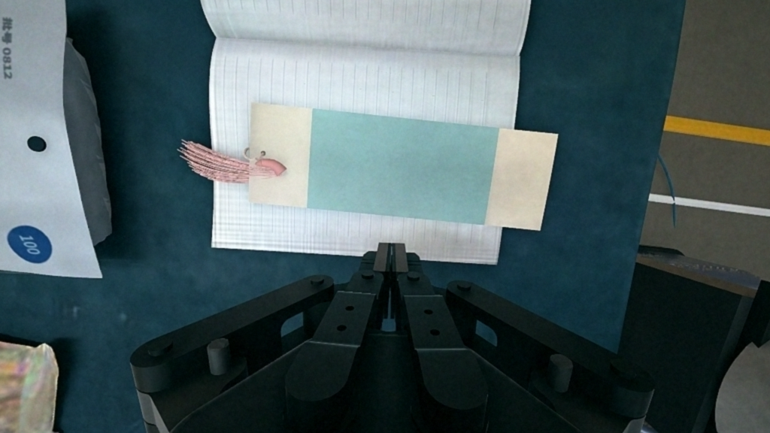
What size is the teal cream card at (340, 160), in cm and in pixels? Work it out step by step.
Physical size ≈ 25.7 cm
Endpoints: (185, 145), (549, 182)
Size in the image = √((549 − 185)² + (182 − 145)²) = 366 px
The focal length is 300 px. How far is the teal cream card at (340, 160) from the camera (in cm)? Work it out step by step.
Distance = focal length × physical size / size in the image = 300 × 25.7 / 366 = 21.1 cm
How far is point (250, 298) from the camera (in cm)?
23.1
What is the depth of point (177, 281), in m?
0.229
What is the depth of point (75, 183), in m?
0.175
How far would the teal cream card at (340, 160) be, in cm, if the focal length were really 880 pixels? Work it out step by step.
Distance = focal length × physical size / size in the image = 880 × 25.7 / 366 = 61.8 cm
